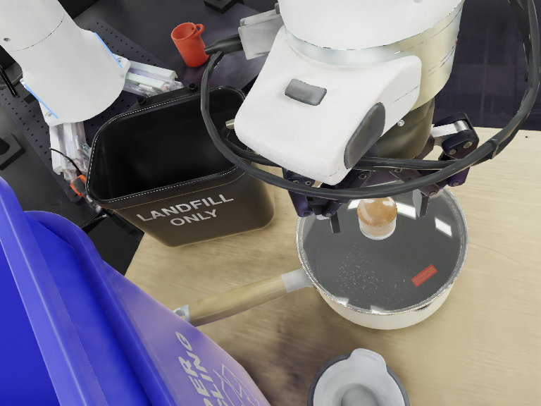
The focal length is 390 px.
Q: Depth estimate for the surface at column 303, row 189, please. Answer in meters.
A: 0.192 m
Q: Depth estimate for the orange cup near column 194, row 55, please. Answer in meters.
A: 0.751 m
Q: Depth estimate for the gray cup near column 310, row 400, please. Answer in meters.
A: 0.339 m
